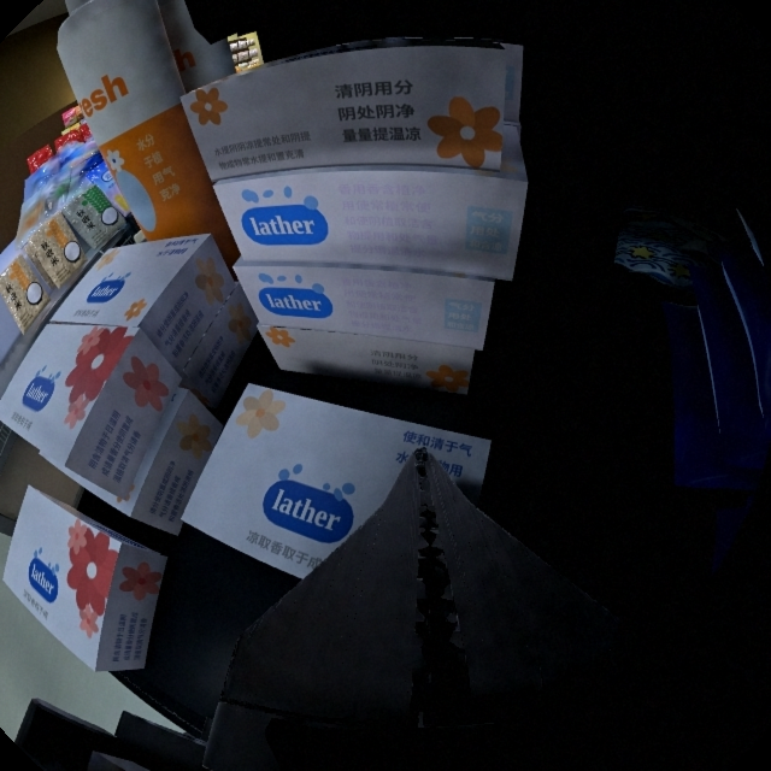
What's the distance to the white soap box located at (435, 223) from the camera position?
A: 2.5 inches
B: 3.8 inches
B
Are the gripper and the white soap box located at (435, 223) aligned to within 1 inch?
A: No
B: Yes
A
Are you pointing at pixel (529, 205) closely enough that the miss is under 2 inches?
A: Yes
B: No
B
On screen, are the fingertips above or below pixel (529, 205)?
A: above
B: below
B
